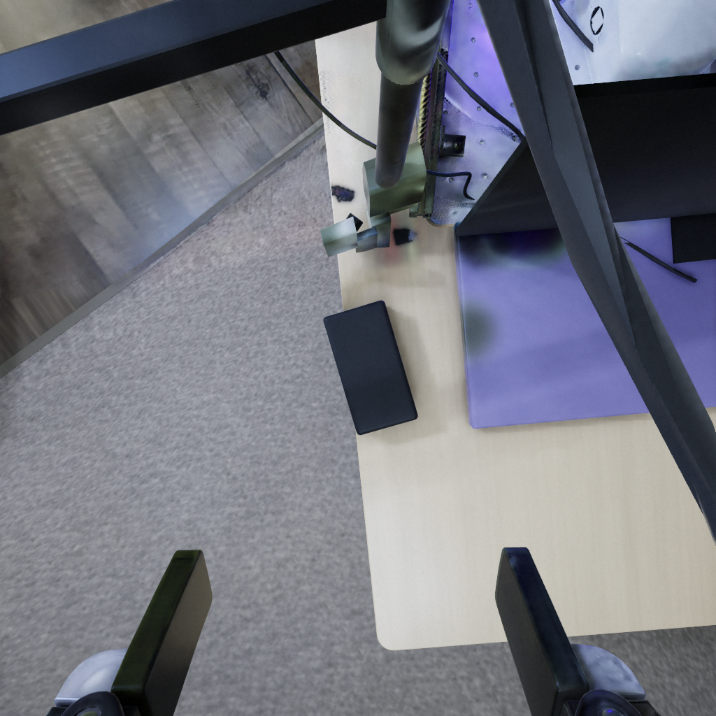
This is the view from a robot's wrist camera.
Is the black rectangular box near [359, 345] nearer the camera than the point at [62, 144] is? Yes.
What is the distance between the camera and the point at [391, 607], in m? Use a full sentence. The camera sees the point at [391, 607] at a depth of 0.551 m.
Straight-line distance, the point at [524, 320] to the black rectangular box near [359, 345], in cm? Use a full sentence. A string stretched from the point at [524, 320] to the black rectangular box near [359, 345] would measure 20.0 cm.
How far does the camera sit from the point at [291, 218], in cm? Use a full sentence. The point at [291, 218] has a depth from the camera of 126.1 cm.
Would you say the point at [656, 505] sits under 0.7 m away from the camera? Yes.
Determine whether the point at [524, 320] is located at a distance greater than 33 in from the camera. No.
